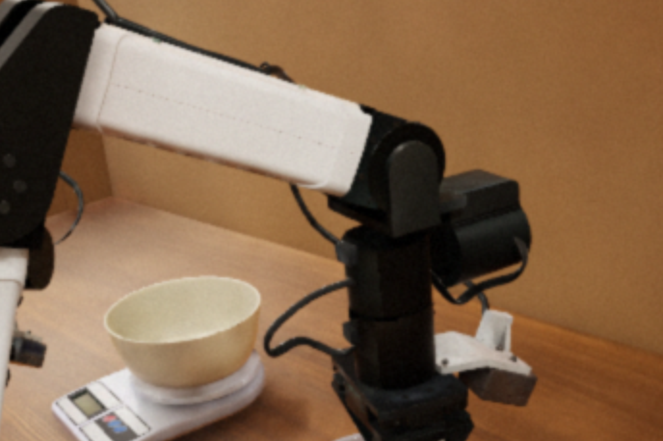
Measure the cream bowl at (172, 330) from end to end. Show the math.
Actual size ≈ 16.3 cm
Edge pixels: (108, 333), (258, 333)
Size in pixels = 258 − 108 = 150 px
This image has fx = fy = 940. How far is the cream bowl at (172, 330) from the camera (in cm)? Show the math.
Depth = focal length × actual size ÷ size in pixels = 940 × 16.3 ÷ 150 = 102.1 cm
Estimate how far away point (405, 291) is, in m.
0.613
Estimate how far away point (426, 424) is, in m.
0.634
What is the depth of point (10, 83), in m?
0.443
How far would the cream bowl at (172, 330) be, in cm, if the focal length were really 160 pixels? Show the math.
Depth = focal length × actual size ÷ size in pixels = 160 × 16.3 ÷ 150 = 17.4 cm
